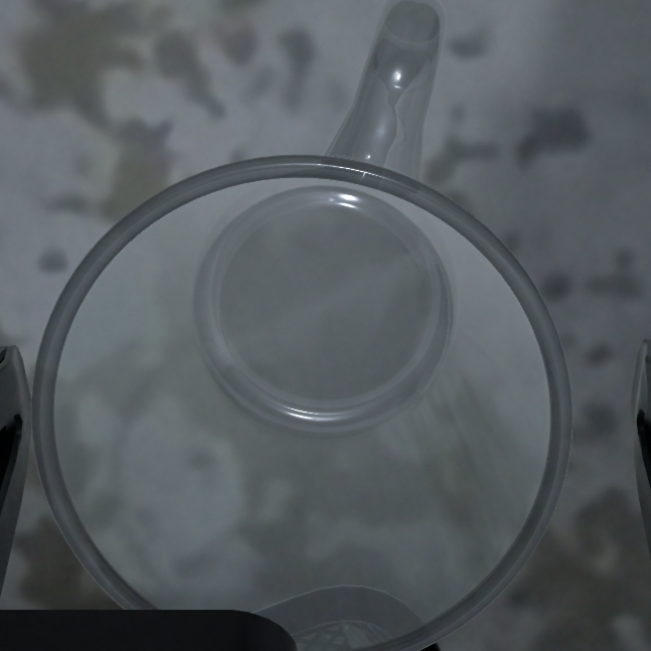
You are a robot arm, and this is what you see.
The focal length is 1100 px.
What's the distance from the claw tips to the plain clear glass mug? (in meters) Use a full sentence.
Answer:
Right now, the plain clear glass mug is 0.037 m from the gripper tips.
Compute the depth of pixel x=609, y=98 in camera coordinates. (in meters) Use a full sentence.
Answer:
Pixel x=609, y=98 is at a depth of 0.226 m.
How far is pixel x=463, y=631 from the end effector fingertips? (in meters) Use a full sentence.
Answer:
The straight-line distance between the gripper tips and pixel x=463, y=631 is 0.100 m.
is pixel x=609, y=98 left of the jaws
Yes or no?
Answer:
no
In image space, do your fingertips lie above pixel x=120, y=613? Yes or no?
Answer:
Yes.
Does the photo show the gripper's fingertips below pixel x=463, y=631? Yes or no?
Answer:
No.
